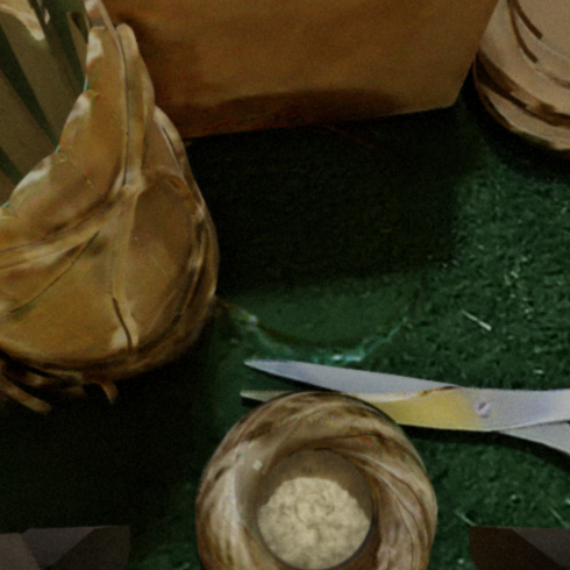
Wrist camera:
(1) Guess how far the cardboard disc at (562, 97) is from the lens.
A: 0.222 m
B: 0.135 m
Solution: A
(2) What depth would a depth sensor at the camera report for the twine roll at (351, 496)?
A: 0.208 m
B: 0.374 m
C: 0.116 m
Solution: A
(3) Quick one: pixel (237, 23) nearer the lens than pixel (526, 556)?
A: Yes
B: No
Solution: B
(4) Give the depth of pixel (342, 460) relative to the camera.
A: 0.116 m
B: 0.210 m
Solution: B
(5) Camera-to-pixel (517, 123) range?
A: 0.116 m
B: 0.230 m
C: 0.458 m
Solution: B
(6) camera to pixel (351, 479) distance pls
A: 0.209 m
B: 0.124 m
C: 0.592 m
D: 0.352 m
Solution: A
